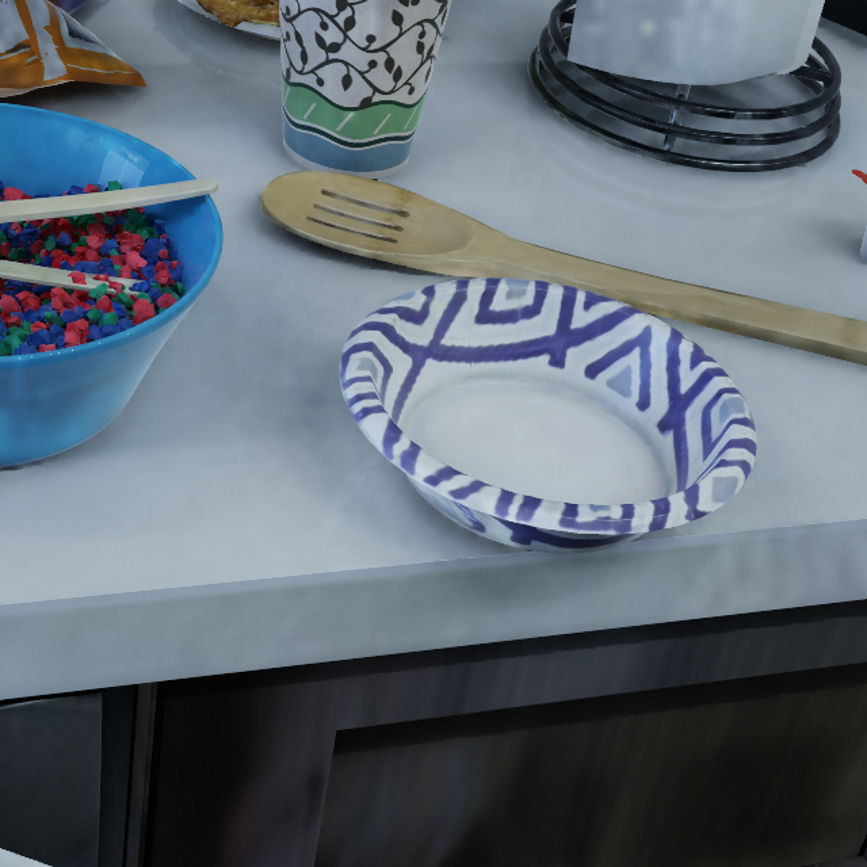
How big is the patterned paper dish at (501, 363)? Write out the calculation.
Actual span ≈ 15.0 cm
Edge pixels: (342, 349), (744, 483)
Apparent span = √((744 - 342)² + (483 - 349)²) = 424 px
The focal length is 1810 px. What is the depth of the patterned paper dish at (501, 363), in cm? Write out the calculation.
Distance = focal length × actual span / apparent span = 1810 × 15.0 / 424 = 64.0 cm
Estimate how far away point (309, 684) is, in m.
0.658
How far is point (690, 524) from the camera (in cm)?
66.1
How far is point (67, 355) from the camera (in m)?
0.574
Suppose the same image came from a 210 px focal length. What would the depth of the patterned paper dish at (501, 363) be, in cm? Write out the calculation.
Distance = focal length × actual span / apparent span = 210 × 15.0 / 424 = 7.4 cm
